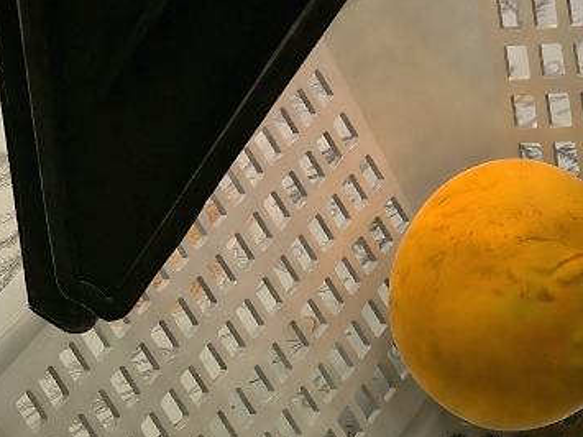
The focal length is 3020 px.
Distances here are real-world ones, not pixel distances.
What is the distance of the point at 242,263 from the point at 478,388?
0.20m

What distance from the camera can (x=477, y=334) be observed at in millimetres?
743

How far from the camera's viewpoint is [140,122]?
48.8 cm

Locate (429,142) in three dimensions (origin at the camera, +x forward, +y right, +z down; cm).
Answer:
(83.0, 3.8, -2.1)

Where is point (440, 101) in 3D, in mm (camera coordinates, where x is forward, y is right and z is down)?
(830, 41, -32)

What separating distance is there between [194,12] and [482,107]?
0.35m

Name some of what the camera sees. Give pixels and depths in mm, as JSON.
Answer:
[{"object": "white plastic basket", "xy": [391, 87], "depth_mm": 826}]

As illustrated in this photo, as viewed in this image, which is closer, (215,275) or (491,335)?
(491,335)

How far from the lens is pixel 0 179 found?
104.4 centimetres

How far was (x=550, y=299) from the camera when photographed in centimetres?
74.0

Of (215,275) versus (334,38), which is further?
(215,275)

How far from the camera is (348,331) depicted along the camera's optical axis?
878 mm

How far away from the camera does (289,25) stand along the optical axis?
49.0 cm

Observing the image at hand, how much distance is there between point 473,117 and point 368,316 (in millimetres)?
82

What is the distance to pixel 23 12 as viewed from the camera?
0.48 m

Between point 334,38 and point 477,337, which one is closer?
point 477,337

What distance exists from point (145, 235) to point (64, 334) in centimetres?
22.4

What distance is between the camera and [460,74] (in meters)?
0.83
